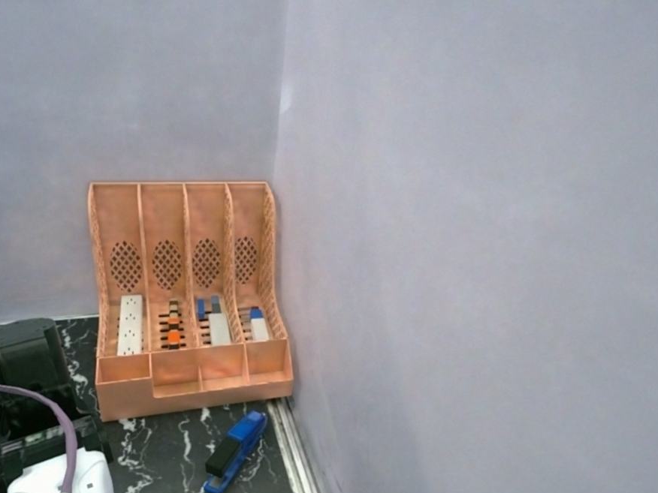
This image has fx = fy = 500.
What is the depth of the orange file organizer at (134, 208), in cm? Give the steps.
Physical size ≈ 42.5 cm
Edges: (173, 182), (197, 408)
Size in the image = √((197 - 173)² + (408 - 182)²) = 227 px
Distance = focal length · physical size / size in the image = 500 · 42.5 / 227 = 93.6 cm
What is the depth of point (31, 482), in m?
0.342
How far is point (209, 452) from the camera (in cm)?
81.5
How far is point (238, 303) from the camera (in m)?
1.126
